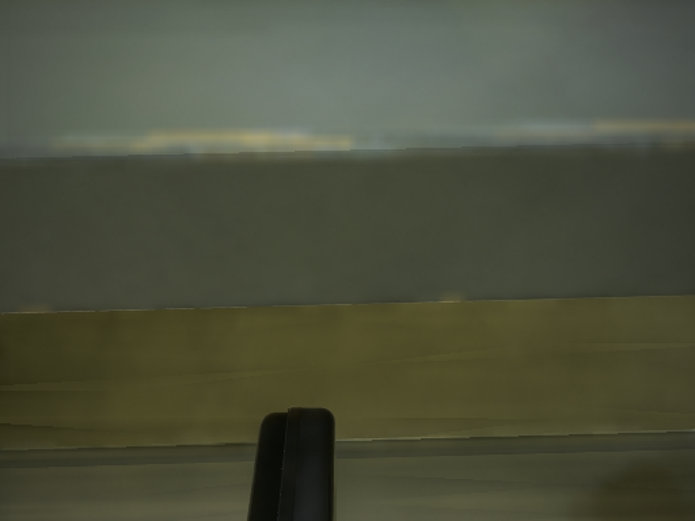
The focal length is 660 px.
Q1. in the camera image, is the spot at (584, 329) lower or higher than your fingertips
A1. higher

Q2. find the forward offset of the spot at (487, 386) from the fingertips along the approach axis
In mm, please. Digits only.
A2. 79

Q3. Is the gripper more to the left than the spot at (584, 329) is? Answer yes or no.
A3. yes

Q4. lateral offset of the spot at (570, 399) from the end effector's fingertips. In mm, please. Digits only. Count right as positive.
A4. 75

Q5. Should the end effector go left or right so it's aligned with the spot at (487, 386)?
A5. right

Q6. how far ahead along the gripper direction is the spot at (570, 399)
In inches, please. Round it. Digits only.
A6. 3

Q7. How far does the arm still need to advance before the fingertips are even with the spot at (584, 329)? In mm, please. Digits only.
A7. 97

